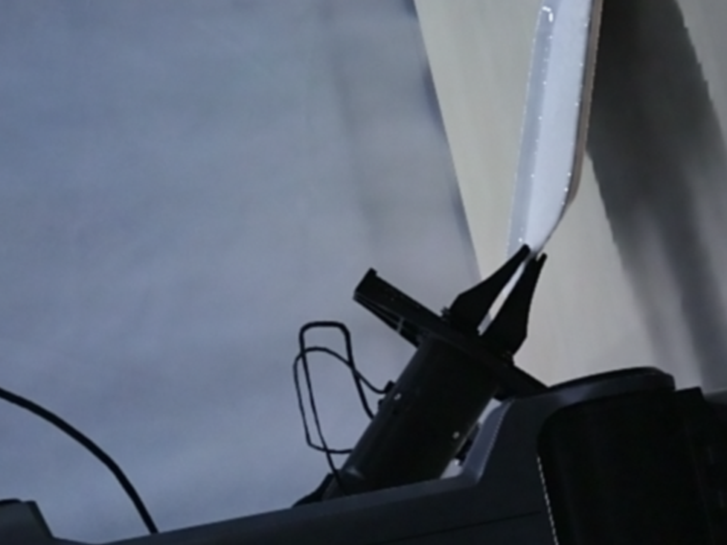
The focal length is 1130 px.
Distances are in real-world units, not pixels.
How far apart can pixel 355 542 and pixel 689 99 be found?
39.6 centimetres

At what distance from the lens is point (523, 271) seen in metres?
0.73

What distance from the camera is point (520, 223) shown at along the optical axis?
844mm

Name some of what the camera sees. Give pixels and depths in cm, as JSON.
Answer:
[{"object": "white tray", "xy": [579, 8], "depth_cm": 78.7}]

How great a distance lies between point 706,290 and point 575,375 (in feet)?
0.98

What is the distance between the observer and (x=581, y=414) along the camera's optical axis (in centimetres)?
43.4

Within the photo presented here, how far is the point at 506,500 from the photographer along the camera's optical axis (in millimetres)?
428

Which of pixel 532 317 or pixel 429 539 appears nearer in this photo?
pixel 429 539

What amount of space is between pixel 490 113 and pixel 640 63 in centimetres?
38.4

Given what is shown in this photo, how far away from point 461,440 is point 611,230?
247 mm

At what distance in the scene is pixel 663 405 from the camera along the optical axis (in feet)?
1.44

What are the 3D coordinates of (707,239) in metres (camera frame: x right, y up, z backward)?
(0.214, 0.020, -0.693)

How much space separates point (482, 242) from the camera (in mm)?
1242

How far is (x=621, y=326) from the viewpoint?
2.829 feet

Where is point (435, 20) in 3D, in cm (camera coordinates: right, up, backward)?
(8.2, 28.6, -129.9)

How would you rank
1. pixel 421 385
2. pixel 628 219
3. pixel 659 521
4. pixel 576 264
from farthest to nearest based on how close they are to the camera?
pixel 576 264 > pixel 628 219 > pixel 421 385 > pixel 659 521

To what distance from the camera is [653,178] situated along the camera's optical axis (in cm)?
76.2
